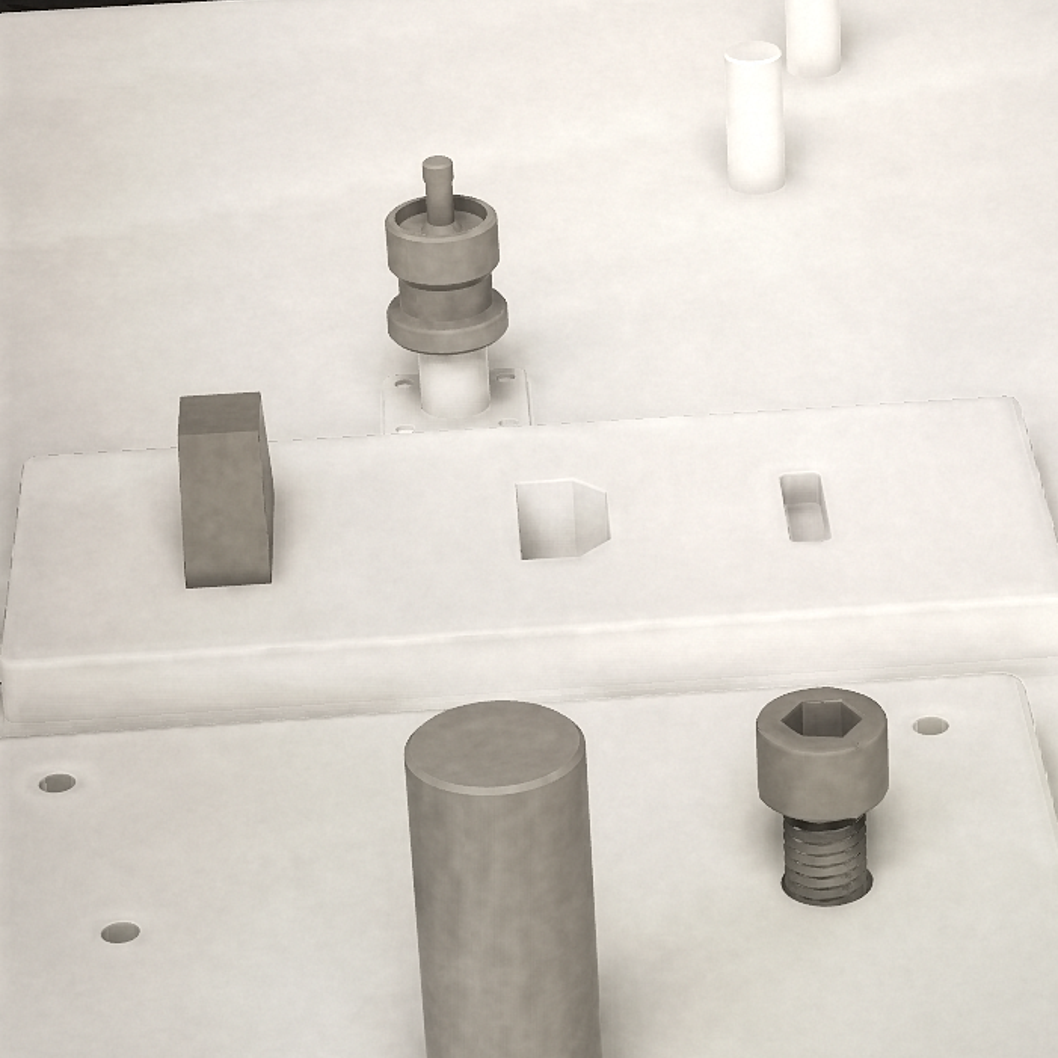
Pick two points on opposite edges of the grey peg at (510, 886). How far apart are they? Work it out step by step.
Physical size: about 1.6 cm
Endpoints: (413, 892), (593, 882)
Size in pixels = sqrt((593 - 413)^2 + (892 - 882)^2) = 180 px
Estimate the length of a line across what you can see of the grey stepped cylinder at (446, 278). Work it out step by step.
Physical size: about 2.4 cm
Endpoints: (444, 155), (448, 354)
Size in pixels = sqrt((448 - 444)^2 + (354 - 155)^2) = 199 px
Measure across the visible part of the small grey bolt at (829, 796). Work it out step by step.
Physical size: about 1.2 cm
Endpoints: (759, 796), (884, 796)
Size in pixels = 884 - 759 = 125 px
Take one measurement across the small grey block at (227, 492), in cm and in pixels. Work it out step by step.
Physical size: about 2.2 cm
Endpoints: (222, 394), (232, 585)
Size in pixels = sqrt((232 - 222)^2 + (585 - 394)^2) = 191 px
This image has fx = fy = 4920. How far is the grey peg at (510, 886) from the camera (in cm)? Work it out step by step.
Depth = focal length * physical size / size in pixels = 4920 * 1.6 / 180 = 43.7 cm
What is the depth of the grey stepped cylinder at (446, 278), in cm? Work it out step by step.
Depth = focal length * physical size / size in pixels = 4920 * 2.4 / 199 = 59.3 cm
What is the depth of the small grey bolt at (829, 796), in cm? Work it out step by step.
Depth = focal length * physical size / size in pixels = 4920 * 1.2 / 125 = 47.2 cm
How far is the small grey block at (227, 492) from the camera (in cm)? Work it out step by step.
Depth = focal length * physical size / size in pixels = 4920 * 2.2 / 191 = 56.7 cm
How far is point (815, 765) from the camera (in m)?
0.472
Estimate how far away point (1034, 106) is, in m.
0.677
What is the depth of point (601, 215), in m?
0.649
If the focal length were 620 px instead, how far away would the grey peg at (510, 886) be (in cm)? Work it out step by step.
Depth = focal length * physical size / size in pixels = 620 * 1.6 / 180 = 5.5 cm
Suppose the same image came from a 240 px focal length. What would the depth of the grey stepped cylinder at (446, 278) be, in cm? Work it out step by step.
Depth = focal length * physical size / size in pixels = 240 * 2.4 / 199 = 2.9 cm
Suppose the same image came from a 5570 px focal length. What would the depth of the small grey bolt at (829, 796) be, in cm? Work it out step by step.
Depth = focal length * physical size / size in pixels = 5570 * 1.2 / 125 = 53.5 cm
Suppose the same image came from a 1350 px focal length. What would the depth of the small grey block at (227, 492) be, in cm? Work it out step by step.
Depth = focal length * physical size / size in pixels = 1350 * 2.2 / 191 = 15.5 cm
